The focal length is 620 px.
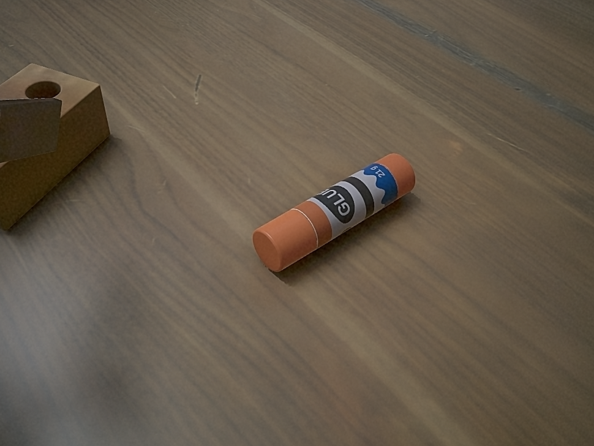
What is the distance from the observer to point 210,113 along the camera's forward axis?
1.424 feet

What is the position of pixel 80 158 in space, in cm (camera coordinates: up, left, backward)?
(4.1, 13.6, -38.9)

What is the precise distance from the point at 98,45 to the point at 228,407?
1.087 feet

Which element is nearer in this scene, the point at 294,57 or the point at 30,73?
the point at 30,73

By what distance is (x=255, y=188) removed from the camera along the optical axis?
383mm

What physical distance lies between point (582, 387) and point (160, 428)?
19.8cm

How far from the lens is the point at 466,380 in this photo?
0.970 ft

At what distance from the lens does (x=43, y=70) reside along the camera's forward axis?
39.1 cm

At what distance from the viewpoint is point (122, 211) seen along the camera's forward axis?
364 millimetres

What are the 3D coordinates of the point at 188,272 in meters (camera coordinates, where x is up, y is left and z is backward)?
(-0.027, 0.058, -0.334)

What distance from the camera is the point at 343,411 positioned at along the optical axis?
0.923ft

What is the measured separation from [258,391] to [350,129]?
20.8 centimetres

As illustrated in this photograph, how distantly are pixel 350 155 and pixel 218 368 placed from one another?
6.99 inches

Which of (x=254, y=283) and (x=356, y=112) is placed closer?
(x=254, y=283)

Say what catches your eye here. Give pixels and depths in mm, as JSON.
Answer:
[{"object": "orange glue stick", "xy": [365, 200], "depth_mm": 348}]

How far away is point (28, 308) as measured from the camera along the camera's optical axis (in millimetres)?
313

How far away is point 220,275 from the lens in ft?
1.093

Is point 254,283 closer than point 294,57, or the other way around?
point 254,283
